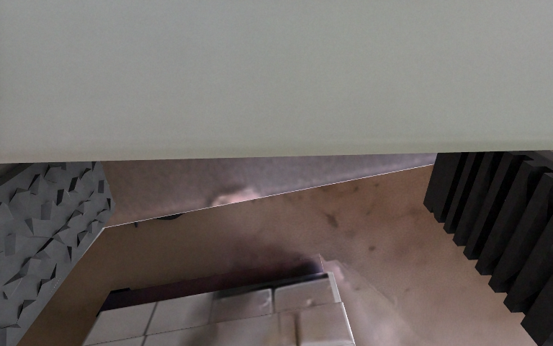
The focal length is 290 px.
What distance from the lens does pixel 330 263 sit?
4.033 feet

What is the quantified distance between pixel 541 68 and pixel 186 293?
1.28 meters

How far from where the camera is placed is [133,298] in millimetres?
1178

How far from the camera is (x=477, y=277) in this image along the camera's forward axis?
130.0 cm

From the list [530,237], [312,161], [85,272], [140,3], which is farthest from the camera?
[85,272]

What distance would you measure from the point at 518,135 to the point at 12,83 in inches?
1.74

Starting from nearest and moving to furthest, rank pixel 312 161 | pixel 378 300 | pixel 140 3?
pixel 140 3, pixel 312 161, pixel 378 300

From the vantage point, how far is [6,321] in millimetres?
43

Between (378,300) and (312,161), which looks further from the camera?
(378,300)

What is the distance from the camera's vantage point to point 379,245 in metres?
1.20

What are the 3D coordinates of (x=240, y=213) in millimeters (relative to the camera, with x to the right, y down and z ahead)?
(-137, 153, 1104)

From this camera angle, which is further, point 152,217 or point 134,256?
point 134,256

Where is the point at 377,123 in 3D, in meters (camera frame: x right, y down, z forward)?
(0.009, -0.004, 0.026)

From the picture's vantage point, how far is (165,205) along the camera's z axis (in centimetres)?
16.5

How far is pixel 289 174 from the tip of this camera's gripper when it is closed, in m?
0.09

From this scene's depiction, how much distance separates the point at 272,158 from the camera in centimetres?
15.5

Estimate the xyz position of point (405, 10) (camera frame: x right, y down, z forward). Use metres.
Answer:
(0.010, -0.012, 0.022)

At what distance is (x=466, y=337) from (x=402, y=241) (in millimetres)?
764

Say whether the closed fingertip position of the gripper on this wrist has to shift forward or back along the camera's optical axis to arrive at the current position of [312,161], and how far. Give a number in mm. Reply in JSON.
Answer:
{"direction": "forward", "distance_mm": 86}

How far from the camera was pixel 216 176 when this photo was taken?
0.16 metres

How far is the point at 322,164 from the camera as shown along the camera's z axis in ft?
0.52

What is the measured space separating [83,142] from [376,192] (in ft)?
3.72

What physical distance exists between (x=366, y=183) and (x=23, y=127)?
1.10m

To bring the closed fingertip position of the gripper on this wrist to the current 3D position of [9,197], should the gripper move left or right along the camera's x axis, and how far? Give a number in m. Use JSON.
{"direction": "left", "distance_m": 0.040}

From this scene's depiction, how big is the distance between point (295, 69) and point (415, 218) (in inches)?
49.59

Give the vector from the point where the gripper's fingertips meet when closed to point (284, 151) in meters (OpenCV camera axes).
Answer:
(0.001, -0.001, -0.043)
